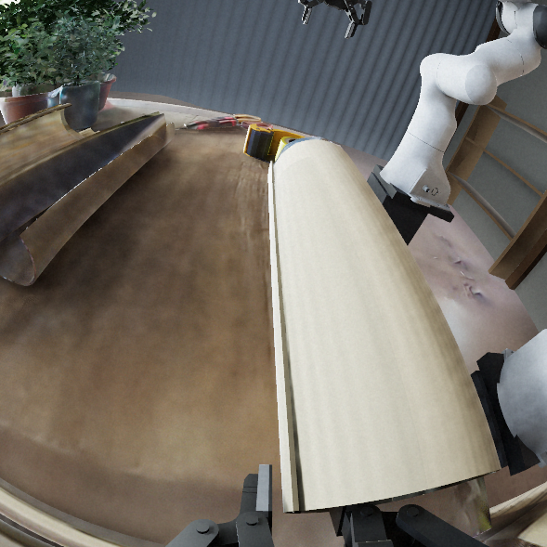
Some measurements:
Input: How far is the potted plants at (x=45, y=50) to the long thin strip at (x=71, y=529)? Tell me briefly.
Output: They're about 30.3 inches apart.
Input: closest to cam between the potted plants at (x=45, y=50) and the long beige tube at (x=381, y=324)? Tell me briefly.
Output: The long beige tube.
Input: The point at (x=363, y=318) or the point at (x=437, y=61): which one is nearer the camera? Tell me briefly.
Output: The closer one is the point at (x=363, y=318).
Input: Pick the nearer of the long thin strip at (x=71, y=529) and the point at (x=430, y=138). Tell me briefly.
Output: Closer: the long thin strip at (x=71, y=529)
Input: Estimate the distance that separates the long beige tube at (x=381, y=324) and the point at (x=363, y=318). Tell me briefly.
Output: Close to 0.4 inches.
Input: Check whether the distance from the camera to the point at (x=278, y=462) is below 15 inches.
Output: Yep
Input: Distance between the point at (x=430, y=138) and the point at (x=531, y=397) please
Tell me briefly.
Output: Around 22.7 inches, point to point.
